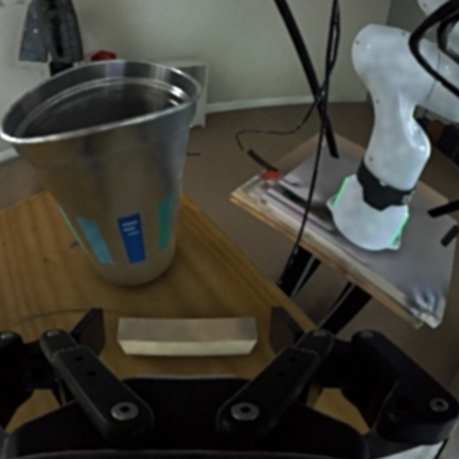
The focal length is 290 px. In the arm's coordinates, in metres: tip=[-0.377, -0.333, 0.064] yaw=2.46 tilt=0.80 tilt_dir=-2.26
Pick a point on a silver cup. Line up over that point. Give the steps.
Silver cup: at (129, 116)
Going straight down, the gripper lands at: (187, 332)
Offset right in the picture: about -0.037 m
Offset up in the picture: about 0.104 m
Picture right, in the arm's axes = (cos(yaw), sin(yaw)) = (cos(2.46), sin(2.46)) = (-0.777, 0.630)
Picture up, in the arm's axes = (-sin(yaw), cos(yaw)) = (-0.630, -0.777)
Move = offset right * picture right + offset up * picture up = -0.037 * (-0.777, 0.630) + 0.104 * (-0.630, -0.777) = (-0.037, -0.104) m
Target = tip + move = (-0.377, -0.333) + (-0.037, -0.104) = (-0.414, -0.437) m
Distance to move = sqrt((-0.037)^2 + (-0.104)^2) = 0.110 m
Lined up before moving (within 0.02 m)? 0.110 >= 0.02, so no
